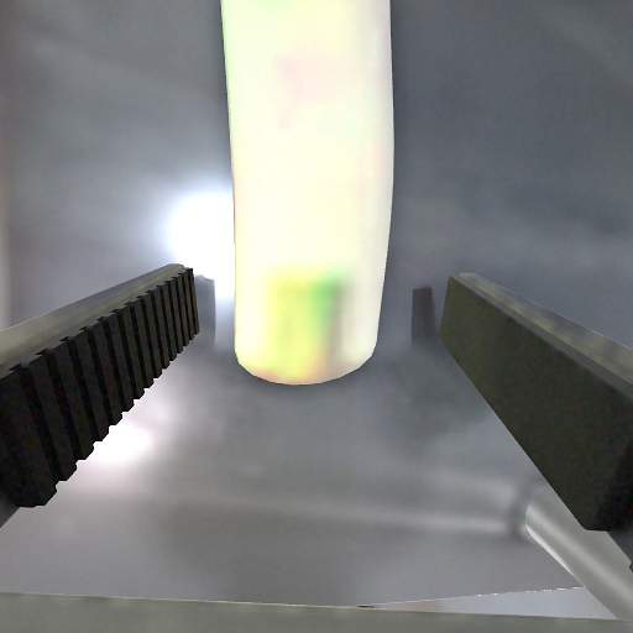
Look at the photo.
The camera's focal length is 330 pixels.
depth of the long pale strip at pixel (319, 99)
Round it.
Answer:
4 inches.
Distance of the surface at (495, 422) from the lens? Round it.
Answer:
6 inches.
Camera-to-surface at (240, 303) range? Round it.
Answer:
5 inches.
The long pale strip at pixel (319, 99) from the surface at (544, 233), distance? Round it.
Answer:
4 inches.
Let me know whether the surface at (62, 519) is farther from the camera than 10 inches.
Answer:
No.
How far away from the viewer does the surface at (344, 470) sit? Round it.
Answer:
5 inches.
